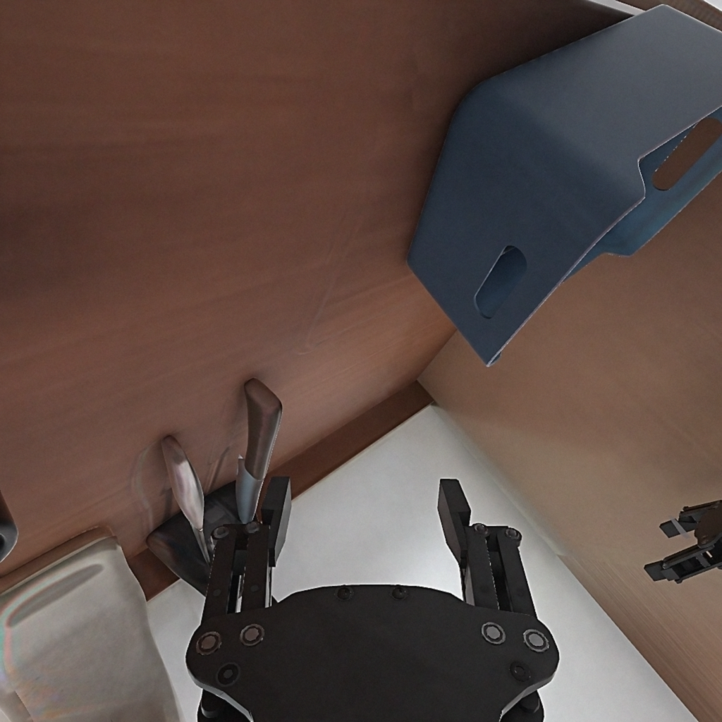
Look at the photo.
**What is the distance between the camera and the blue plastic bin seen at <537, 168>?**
It's 22.2 cm away.

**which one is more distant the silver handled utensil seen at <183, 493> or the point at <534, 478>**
I think the point at <534, 478>.

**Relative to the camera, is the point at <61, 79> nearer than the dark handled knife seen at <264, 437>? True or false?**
True.

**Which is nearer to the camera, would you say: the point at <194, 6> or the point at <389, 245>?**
The nearer one is the point at <194, 6>.

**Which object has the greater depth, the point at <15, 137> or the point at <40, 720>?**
The point at <40, 720> is deeper.

